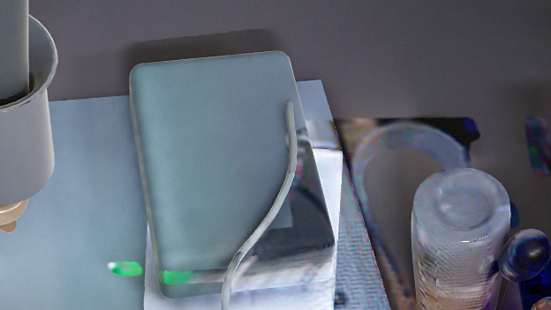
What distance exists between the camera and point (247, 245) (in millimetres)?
1032

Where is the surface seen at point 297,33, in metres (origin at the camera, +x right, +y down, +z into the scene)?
(0.013, -0.071, 1.194)

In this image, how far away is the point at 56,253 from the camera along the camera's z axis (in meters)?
1.076

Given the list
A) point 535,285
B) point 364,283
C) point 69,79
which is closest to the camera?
point 535,285

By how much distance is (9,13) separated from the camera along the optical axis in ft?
2.376

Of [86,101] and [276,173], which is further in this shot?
[86,101]

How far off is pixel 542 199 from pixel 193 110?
0.203 m

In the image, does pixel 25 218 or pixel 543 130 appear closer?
pixel 25 218

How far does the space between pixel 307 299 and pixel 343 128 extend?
126 millimetres

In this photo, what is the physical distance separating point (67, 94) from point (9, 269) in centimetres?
12.6

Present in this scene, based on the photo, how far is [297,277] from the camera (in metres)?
1.058

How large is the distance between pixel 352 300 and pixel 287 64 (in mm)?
136

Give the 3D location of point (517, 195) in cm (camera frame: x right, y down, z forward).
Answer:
(13.4, 2.3, 113.6)

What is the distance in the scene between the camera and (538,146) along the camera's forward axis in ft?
3.803

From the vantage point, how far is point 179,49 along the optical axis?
1178 mm

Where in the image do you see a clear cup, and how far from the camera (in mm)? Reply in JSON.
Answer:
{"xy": [449, 233], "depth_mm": 1006}

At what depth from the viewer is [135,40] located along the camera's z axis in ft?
3.866

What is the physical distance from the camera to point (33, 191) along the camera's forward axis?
0.796 metres
